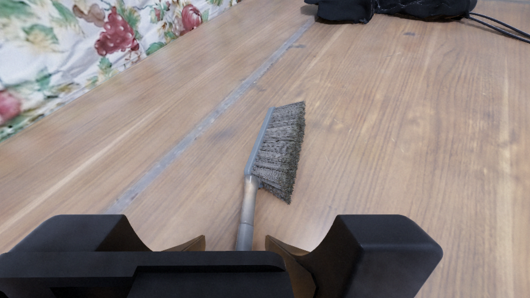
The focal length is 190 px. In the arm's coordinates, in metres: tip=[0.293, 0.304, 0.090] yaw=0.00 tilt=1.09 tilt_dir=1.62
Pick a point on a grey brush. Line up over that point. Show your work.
Grey brush: pixel (286, 141)
Going straight down, the gripper lands at: (238, 245)
Offset right in the picture: about 0.059 m
Offset up in the picture: about 0.114 m
Picture right, in the arm's axes = (cos(yaw), sin(yaw)) = (cos(0.00), sin(0.00)) = (1.000, 0.000)
Picture up, in the arm's axes = (-sin(yaw), cos(yaw)) = (0.000, 1.000)
Move = offset right * picture right + offset up * picture up = 0.059 * (1.000, 0.000) + 0.114 * (0.000, 1.000) = (0.059, 0.114) m
Target = tip + move = (0.293, 0.304) + (0.059, 0.114) = (0.352, 0.418) m
Distance to move = sqrt(0.059^2 + 0.114^2) = 0.128 m
Lined up before moving (within 0.02 m)? 0.128 >= 0.02, so no
